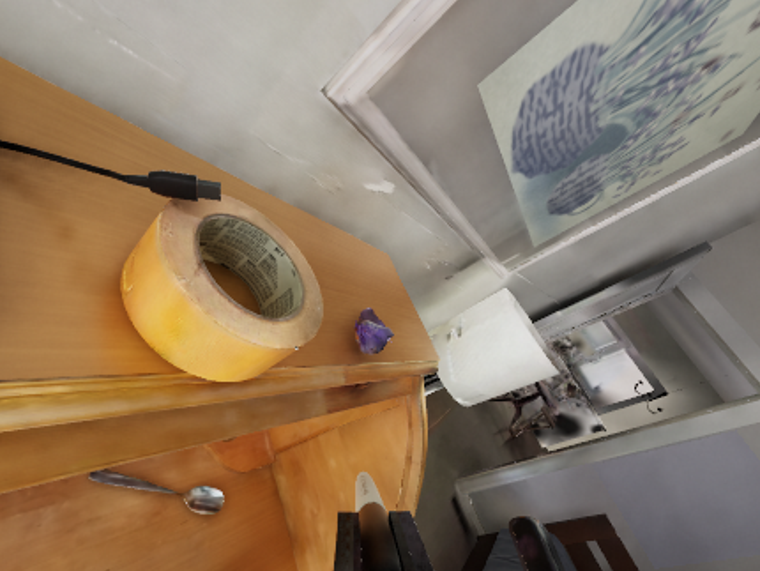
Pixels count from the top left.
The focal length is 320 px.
Break down the path from the hand to the purple packaging at (375, 338) into its three gripper-frame parts. (Unit: centimeters) Tell me briefly.
Travel 2.0 centimeters to the right, 6.4 centimeters up and 21.6 centimeters forward.

Break down the path from the hand to the tape roll at (212, 350) into its three gripper-frame parts. (Unit: centimeters) Tell me briefly.
Travel 8.1 centimeters to the left, 5.8 centimeters up and 6.5 centimeters forward.

